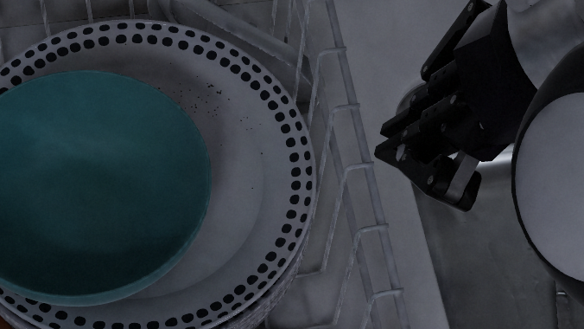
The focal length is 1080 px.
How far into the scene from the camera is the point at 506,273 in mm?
1036

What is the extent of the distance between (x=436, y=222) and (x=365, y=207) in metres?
0.173

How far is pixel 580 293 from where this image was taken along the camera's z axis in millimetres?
364

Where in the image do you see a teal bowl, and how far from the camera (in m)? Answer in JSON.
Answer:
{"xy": [114, 202], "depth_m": 0.802}

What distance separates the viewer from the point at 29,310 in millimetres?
748

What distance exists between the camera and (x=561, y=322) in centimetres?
101.2

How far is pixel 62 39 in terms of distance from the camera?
33.33 inches

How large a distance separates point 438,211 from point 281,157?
288 millimetres

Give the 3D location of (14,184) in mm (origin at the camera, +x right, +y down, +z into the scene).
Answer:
(-197, 15, 790)

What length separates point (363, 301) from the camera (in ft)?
2.834

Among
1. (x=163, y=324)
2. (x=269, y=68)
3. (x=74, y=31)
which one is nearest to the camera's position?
(x=163, y=324)

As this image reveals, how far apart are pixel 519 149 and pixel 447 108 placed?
20.3 cm

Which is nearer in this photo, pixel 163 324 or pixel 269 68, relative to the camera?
pixel 163 324

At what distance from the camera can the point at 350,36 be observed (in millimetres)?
981

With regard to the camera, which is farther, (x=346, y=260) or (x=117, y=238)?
(x=346, y=260)

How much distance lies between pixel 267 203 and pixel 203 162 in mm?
72

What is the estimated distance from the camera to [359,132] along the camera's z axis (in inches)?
28.26

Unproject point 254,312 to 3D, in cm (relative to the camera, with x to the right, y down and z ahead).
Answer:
(-2.7, 10.7, 78.5)
